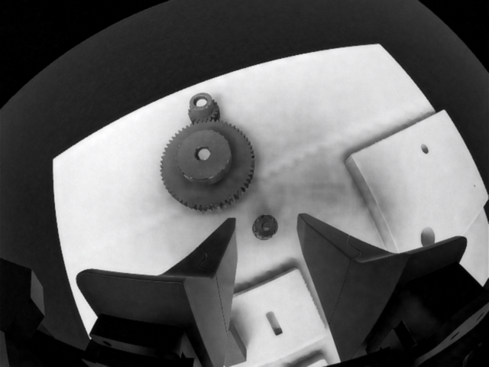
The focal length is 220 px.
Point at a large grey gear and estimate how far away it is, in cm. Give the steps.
Pixel: (182, 184)
Endpoints: (159, 165), (254, 165)
Size in pixels = 254 - 159 = 95 px
Real size ~ 6.2 cm
Distance = focal length * real size / size in pixels = 220 * 6.2 / 95 = 14.4 cm
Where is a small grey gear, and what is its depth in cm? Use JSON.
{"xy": [205, 110], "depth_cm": 13.9}
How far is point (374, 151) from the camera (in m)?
0.134
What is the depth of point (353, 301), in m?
0.056
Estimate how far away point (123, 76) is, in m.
0.189
